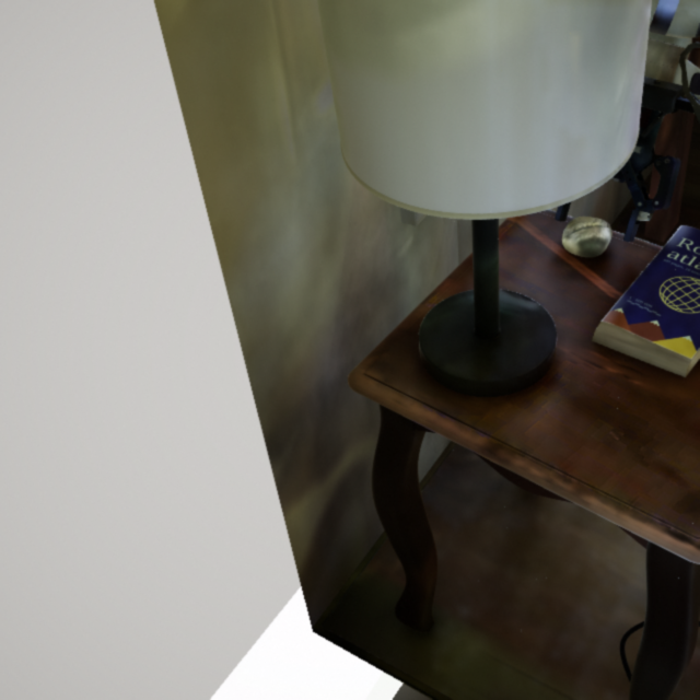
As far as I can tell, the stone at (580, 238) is 119.9 cm from the camera.
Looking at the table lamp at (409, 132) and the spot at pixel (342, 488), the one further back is the spot at pixel (342, 488).
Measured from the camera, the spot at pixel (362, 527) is 150.9 cm away.
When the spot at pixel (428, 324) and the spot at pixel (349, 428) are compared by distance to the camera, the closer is the spot at pixel (428, 324).
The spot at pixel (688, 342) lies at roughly 105.8 cm from the camera.
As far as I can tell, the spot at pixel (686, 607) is 101.0 cm from the camera.
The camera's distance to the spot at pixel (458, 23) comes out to 72.4 cm.
